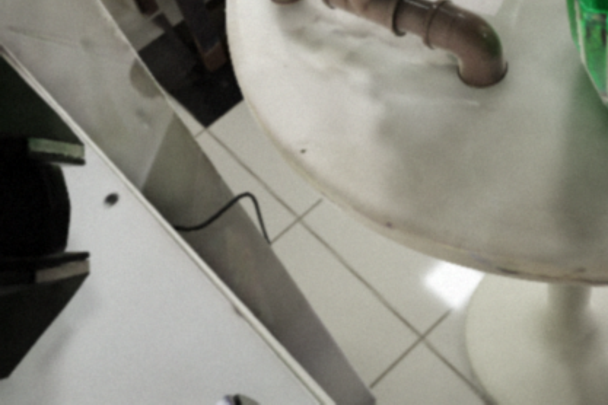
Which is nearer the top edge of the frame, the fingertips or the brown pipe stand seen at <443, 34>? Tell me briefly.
The brown pipe stand seen at <443, 34> is closer to the top edge than the fingertips.
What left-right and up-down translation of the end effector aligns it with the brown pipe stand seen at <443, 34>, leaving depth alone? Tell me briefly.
Slide 102mm to the right and 107mm up.
